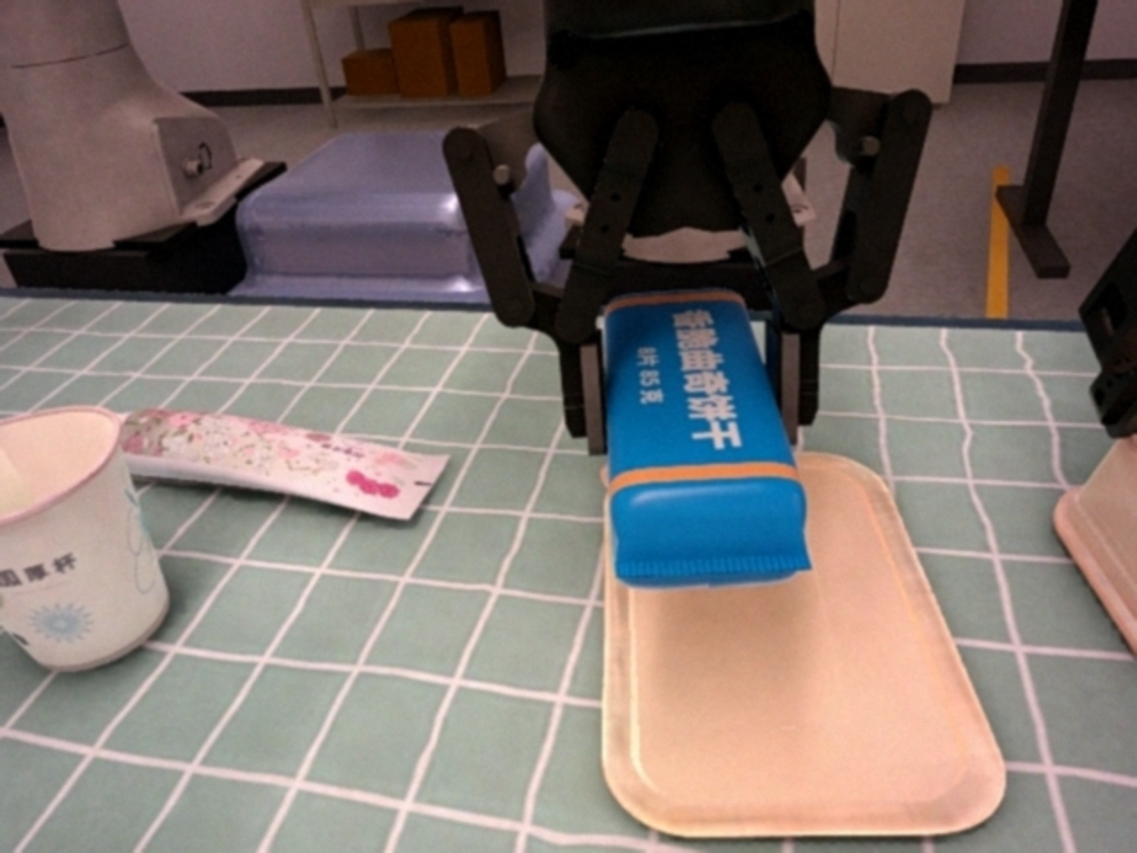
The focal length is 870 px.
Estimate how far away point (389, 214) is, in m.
0.682
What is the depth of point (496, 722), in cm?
29.8
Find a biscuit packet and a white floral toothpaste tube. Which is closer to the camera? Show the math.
Biscuit packet: pixel (679, 425), depth ≈ 25.1 cm
White floral toothpaste tube: pixel (258, 450), depth ≈ 40.6 cm
Compare the depths: 25.1 < 40.6
Answer: biscuit packet
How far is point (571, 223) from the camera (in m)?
0.662
